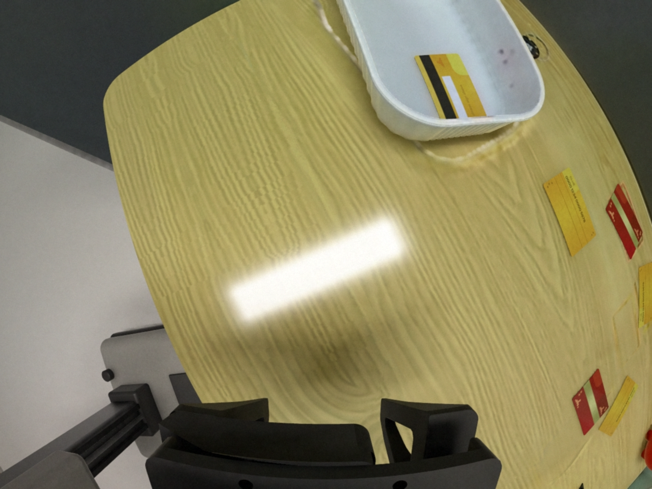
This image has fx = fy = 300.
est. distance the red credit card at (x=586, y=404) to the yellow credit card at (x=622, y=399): 99 millimeters
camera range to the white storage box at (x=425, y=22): 267 millimeters
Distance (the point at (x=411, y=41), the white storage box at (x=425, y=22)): 40 millimeters
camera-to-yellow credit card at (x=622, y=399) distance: 245 millimeters
